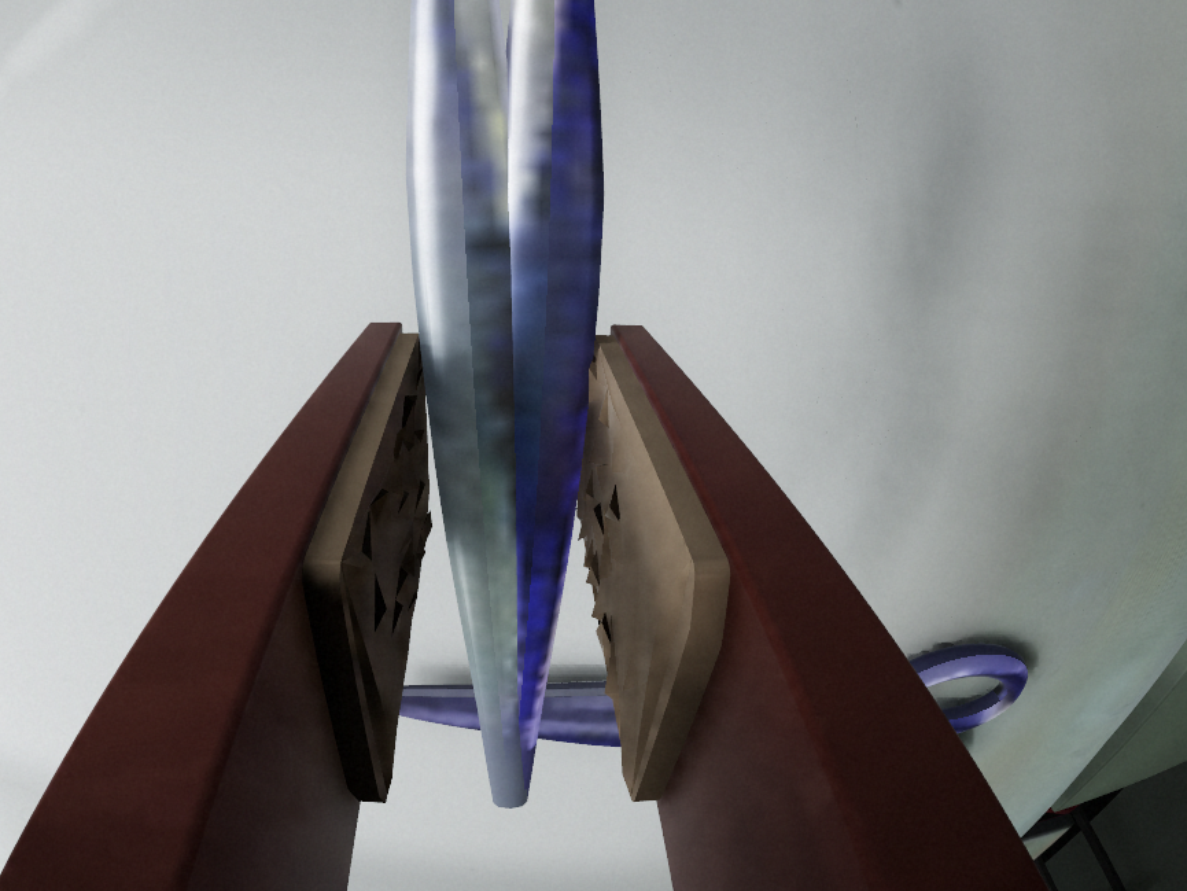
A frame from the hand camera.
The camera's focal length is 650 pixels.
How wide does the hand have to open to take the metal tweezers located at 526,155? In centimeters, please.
1.7
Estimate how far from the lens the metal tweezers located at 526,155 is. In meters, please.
0.052
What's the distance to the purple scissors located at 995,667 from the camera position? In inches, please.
6.7
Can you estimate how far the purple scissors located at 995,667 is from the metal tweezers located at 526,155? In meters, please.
0.230
